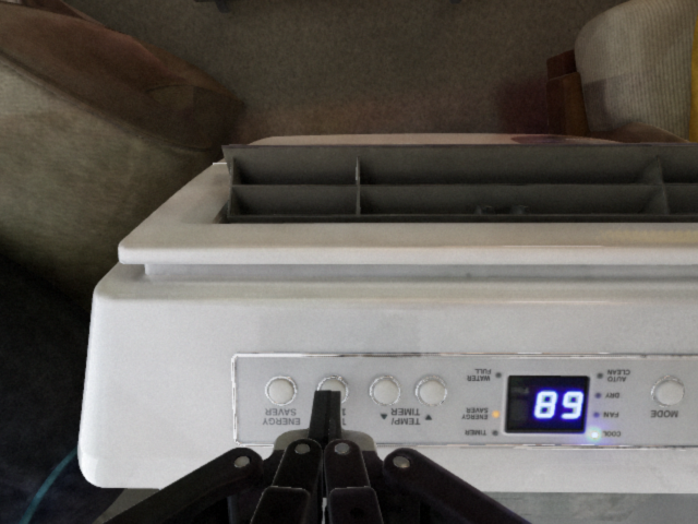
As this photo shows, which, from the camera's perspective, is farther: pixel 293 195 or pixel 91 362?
pixel 293 195

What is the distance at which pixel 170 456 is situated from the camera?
7.32 inches

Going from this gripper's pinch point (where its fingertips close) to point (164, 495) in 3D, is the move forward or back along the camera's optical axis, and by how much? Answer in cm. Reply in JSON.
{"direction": "back", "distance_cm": 6.6}

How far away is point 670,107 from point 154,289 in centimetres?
67.4

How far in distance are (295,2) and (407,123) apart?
0.372m

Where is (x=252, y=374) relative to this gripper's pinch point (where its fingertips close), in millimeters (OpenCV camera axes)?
(-38, -11, 17)

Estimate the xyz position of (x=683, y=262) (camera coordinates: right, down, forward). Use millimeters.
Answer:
(164, 0, 186)

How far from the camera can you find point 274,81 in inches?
34.94

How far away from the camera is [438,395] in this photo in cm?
18.0

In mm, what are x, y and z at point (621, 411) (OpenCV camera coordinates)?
(133, 73, 184)

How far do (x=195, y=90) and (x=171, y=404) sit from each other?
1.940 feet

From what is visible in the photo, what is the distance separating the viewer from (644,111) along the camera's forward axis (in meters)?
0.524

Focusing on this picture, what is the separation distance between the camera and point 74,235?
0.967ft

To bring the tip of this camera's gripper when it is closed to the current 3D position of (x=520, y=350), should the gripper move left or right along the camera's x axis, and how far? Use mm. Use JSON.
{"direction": "right", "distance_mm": 92}

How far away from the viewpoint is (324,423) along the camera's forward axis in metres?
0.136

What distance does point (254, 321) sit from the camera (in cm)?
17.8

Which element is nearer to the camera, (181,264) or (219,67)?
(181,264)

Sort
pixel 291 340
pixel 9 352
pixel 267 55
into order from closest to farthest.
pixel 291 340 < pixel 9 352 < pixel 267 55

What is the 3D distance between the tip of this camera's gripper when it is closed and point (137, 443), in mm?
103

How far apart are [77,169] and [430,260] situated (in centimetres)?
27.4

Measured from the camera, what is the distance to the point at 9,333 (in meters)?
0.226

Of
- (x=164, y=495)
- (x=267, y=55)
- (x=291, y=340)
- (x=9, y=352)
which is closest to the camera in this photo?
(x=164, y=495)

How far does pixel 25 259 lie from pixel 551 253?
376 millimetres

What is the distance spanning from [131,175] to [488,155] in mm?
271

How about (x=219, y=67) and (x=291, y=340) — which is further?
(x=219, y=67)

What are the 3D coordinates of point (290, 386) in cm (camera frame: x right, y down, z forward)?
(-2.9, 6.1, 18.0)

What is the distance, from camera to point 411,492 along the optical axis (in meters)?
0.105
